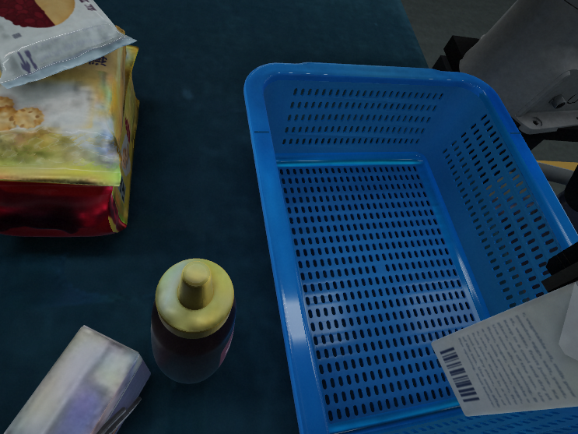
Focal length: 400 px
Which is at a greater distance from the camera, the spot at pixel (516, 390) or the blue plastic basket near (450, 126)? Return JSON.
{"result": "blue plastic basket near (450, 126)"}

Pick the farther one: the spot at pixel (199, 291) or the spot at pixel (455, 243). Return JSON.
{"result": "spot at pixel (455, 243)"}

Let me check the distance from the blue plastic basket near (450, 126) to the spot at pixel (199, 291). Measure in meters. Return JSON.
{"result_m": 0.369}

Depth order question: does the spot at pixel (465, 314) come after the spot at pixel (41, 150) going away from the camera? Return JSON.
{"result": true}

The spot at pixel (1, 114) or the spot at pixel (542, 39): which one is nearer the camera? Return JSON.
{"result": "spot at pixel (1, 114)"}

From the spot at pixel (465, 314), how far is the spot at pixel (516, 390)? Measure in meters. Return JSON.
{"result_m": 0.230}

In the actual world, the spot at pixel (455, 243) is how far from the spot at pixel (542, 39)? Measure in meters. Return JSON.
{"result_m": 0.265}

